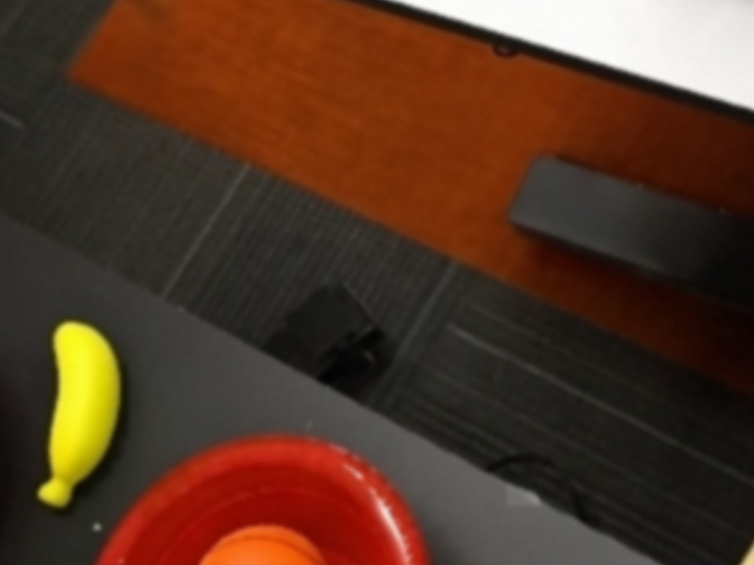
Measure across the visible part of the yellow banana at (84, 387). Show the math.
Real size ≈ 8.1 cm
Edges: (75, 482), (91, 327)
Apparent size = √((91 - 75)² + (482 - 327)²) = 156 px
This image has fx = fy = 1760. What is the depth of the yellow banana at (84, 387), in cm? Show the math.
Depth = focal length × real size / apparent size = 1760 × 8.1 / 156 = 91.4 cm
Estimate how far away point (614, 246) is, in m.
1.657
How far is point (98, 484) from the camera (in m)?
0.906
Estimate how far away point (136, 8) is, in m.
2.029
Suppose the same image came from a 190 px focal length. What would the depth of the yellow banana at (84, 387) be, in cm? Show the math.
Depth = focal length × real size / apparent size = 190 × 8.1 / 156 = 9.9 cm
